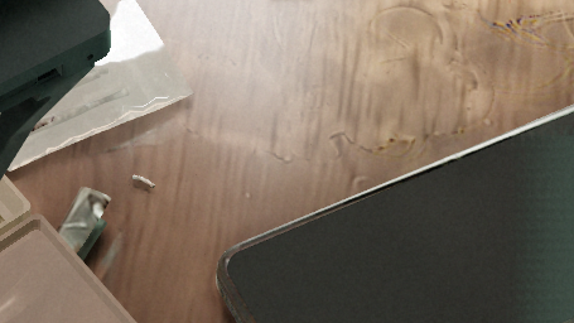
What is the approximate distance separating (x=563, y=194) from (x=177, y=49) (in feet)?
0.475

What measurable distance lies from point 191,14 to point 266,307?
0.428ft

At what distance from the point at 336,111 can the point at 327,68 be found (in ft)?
0.061

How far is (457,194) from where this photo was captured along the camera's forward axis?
1033 millimetres

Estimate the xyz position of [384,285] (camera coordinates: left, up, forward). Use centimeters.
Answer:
(-3.2, -4.0, 101.0)

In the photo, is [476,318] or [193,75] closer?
[476,318]

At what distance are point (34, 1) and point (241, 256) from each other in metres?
0.138

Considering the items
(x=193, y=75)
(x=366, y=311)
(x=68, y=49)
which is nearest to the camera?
(x=68, y=49)

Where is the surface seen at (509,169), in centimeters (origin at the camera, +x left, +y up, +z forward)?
(-7.4, -0.3, 104.0)

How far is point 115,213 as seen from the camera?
1033 mm

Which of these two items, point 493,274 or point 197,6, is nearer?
point 493,274

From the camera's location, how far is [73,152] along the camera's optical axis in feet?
3.437

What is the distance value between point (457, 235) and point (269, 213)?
0.063 meters

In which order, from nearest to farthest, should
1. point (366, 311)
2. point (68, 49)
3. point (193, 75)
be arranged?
point (68, 49) < point (366, 311) < point (193, 75)

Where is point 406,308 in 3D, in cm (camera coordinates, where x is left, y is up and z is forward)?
(-3.9, -4.7, 100.5)

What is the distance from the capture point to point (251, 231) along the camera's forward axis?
103.1 cm

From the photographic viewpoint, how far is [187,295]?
1015 mm

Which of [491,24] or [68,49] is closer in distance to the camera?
[68,49]

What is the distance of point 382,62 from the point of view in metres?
1.076

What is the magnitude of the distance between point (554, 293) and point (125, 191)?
0.147m

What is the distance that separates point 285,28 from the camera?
42.64 inches

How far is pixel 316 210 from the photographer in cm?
103.7

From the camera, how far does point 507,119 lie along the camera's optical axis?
3.489 ft
